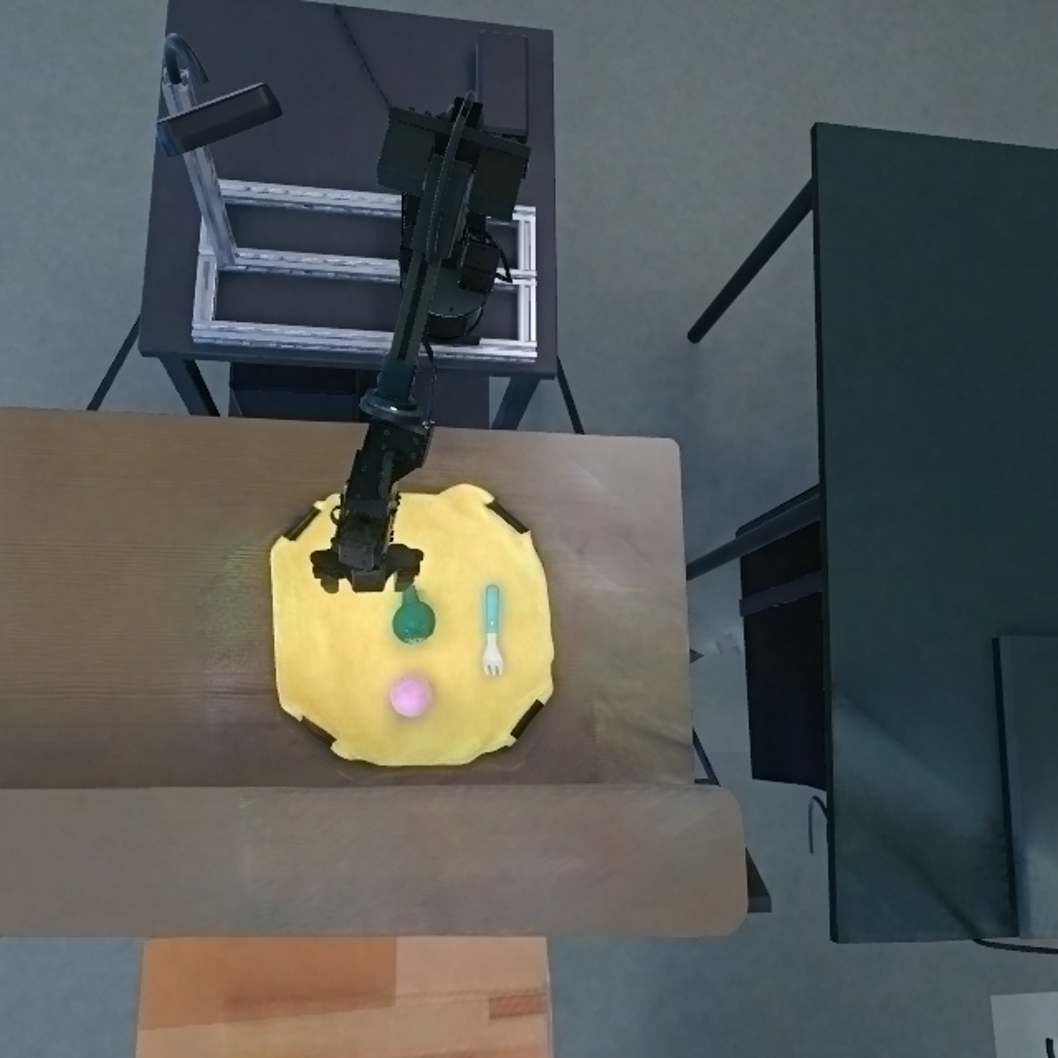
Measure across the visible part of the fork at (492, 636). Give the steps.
True size ≈ 9.8 cm
Edge pixels: (492, 583), (492, 674)
Size in pixels = 674 - 583 = 91 px
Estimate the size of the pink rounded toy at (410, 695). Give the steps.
True size ≈ 4.3 cm
Edge pixels: (410, 674), (410, 715)
Size in pixels = 715 - 674 = 41 px
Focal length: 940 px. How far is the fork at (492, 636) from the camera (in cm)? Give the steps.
Depth = focal length * true size / size in pixels = 940 * 9.8 / 91 = 101.2 cm
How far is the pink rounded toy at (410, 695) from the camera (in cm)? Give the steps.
Depth = focal length * true size / size in pixels = 940 * 4.3 / 41 = 98.6 cm
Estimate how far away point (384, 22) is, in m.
1.16
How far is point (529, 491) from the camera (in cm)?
106.6
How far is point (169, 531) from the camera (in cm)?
99.0
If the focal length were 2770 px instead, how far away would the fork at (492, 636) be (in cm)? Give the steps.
Depth = focal length * true size / size in pixels = 2770 * 9.8 / 91 = 298.3 cm
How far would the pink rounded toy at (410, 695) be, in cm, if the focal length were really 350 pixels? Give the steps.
Depth = focal length * true size / size in pixels = 350 * 4.3 / 41 = 36.7 cm
